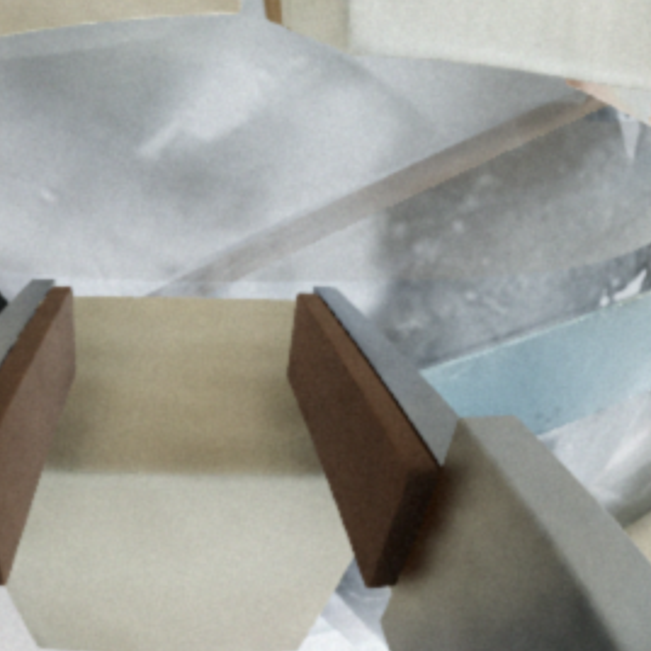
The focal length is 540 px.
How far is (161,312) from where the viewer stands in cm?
10.6

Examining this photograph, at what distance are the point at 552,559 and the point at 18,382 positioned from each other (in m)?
0.05

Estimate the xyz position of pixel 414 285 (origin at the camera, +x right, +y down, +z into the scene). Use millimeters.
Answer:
(32, -14, 194)

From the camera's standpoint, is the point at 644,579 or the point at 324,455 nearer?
the point at 644,579

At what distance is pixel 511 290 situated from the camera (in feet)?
0.68

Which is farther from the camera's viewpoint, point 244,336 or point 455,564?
point 244,336

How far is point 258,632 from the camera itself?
0.379ft

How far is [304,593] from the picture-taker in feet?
0.35

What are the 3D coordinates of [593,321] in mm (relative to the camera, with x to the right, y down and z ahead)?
(123, -3, 225)

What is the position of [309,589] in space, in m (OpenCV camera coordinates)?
(-0.001, 0.055, 0.104)

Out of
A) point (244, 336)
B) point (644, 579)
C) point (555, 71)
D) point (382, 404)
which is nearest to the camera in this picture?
point (644, 579)

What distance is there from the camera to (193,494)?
3.06 inches

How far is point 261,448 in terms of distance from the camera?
0.08 m

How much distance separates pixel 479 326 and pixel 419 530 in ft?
0.58

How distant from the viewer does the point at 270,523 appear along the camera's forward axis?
8.6 cm

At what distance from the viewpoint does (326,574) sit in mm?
102

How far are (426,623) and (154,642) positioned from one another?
10.0 cm

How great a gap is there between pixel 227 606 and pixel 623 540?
0.10 m

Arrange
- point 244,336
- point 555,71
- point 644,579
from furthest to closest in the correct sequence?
point 244,336 → point 555,71 → point 644,579

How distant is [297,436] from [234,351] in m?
0.02

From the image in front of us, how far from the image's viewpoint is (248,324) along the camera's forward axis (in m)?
0.11

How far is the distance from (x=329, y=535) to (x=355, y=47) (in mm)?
79

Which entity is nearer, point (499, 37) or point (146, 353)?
point (499, 37)
